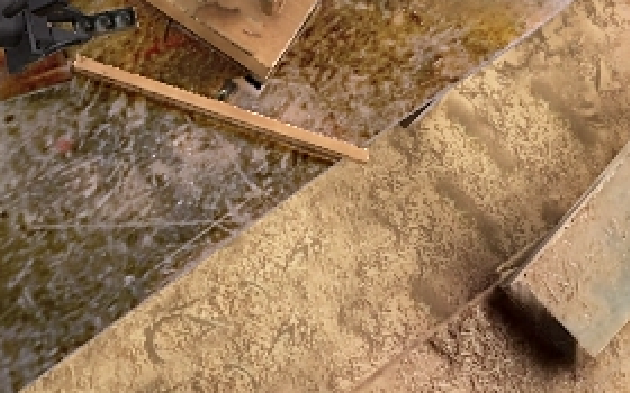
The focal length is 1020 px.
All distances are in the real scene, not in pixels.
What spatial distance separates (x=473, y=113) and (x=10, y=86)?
50.38 inches

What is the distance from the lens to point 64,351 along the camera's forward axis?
4.216 feet

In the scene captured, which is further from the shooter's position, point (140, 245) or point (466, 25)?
point (466, 25)

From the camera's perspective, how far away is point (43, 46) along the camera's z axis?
1.20 meters

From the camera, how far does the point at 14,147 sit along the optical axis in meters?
1.33

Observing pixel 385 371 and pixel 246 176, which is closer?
pixel 246 176

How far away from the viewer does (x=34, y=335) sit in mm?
1282

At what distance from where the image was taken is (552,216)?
2355mm

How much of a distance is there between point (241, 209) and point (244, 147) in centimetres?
8.9

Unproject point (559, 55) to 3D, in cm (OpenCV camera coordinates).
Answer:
(57.7, -33.4, 246.3)

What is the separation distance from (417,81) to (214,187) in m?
0.34

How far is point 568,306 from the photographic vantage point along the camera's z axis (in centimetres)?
220.6

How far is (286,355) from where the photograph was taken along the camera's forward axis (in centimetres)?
213.5

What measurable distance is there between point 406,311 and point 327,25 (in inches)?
35.68

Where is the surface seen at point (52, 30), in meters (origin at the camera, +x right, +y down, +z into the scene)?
(-0.308, -0.195, 1.202)

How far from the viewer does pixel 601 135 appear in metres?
2.44

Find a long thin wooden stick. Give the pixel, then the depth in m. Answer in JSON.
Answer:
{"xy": [221, 111], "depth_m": 1.397}

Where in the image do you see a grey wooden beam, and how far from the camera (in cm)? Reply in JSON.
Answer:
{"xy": [610, 216], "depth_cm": 228.2}

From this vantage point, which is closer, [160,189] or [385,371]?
[160,189]
